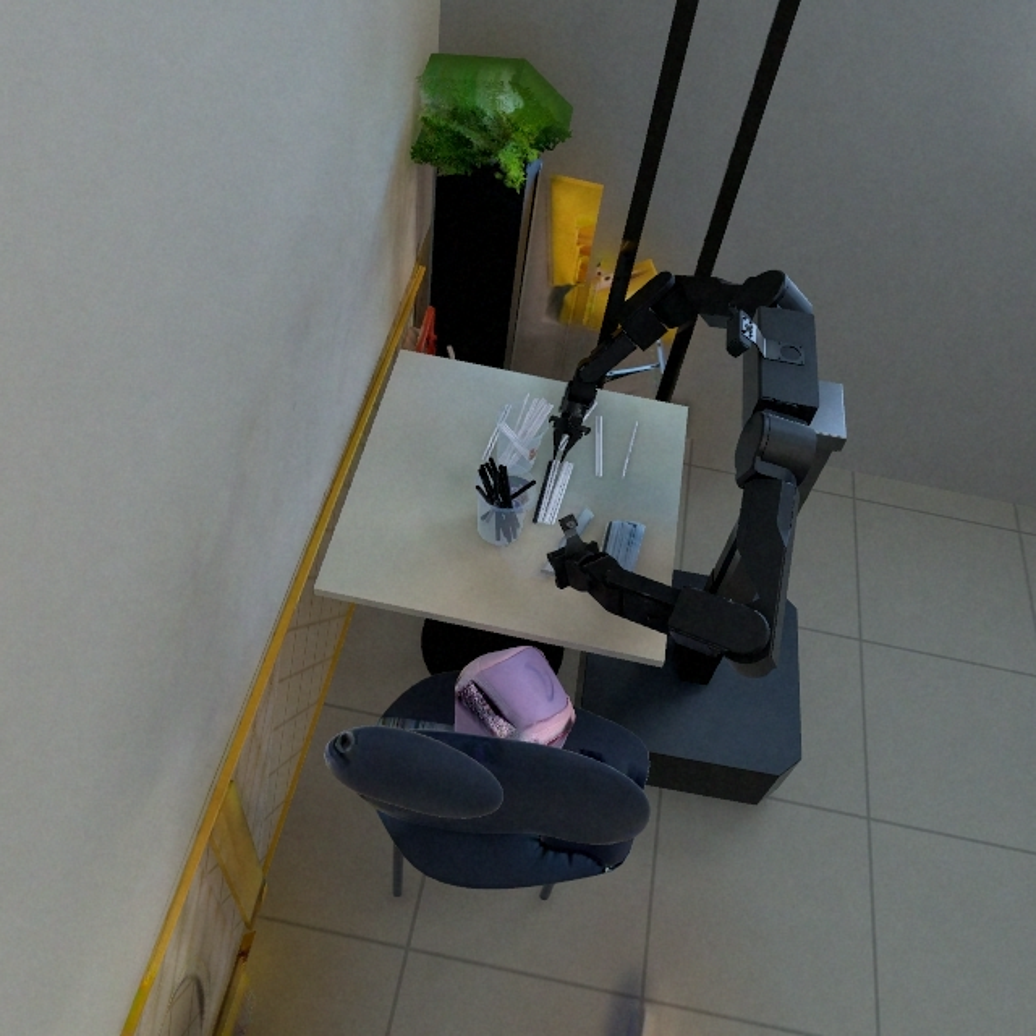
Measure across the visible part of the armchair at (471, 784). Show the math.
True span ≈ 59.5 cm
Edges: (338, 781), (643, 788)
Apparent span = √((643 - 338)² + (788 - 781)²) = 305 px
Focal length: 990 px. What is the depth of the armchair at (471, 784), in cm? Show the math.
Depth = focal length · true span / apparent span = 990 · 59.5 / 305 = 193.1 cm
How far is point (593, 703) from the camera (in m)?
2.678
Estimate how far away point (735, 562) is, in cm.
231.9
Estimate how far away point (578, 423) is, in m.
2.348
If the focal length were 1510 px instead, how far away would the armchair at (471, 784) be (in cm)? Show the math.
Depth = focal length · true span / apparent span = 1510 · 59.5 / 305 = 294.6 cm
